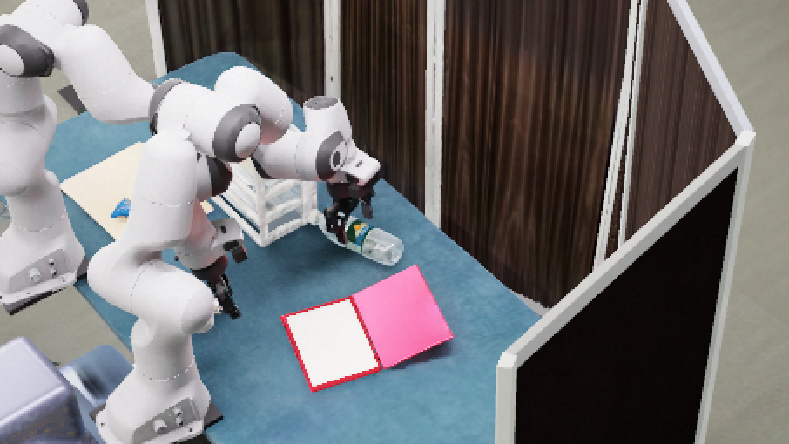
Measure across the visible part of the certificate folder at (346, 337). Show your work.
Physical size ≈ 30.7 cm
Edge pixels: (296, 357), (436, 303)
Size in pixels = √((436 − 296)² + (357 − 303)²) = 150 px
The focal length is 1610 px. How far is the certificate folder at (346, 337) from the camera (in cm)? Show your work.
Depth = focal length × physical size / size in pixels = 1610 × 30.7 / 150 = 329.5 cm
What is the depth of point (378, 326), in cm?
331.1
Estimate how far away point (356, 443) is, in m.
3.119
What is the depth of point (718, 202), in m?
2.225
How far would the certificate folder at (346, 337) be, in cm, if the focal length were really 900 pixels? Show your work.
Depth = focal length × physical size / size in pixels = 900 × 30.7 / 150 = 184.2 cm
